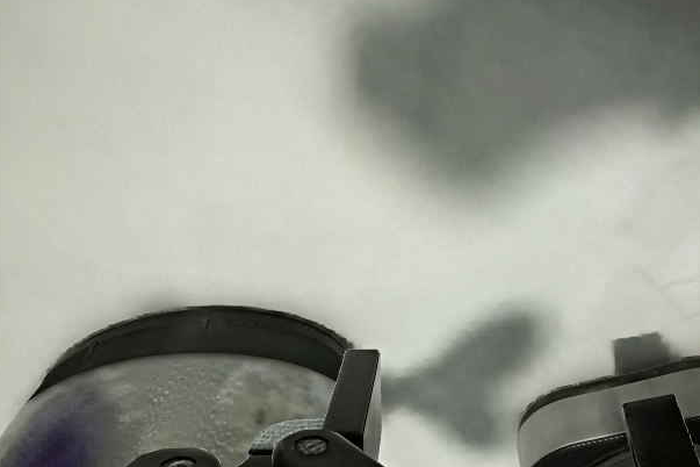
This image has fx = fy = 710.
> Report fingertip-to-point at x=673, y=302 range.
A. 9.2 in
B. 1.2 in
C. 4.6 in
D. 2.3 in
A
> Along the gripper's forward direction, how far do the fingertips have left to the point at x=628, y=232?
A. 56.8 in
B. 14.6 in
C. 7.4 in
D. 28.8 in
C
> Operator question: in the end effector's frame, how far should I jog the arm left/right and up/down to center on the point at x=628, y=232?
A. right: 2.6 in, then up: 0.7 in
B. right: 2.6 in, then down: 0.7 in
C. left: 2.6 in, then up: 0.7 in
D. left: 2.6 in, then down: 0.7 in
B
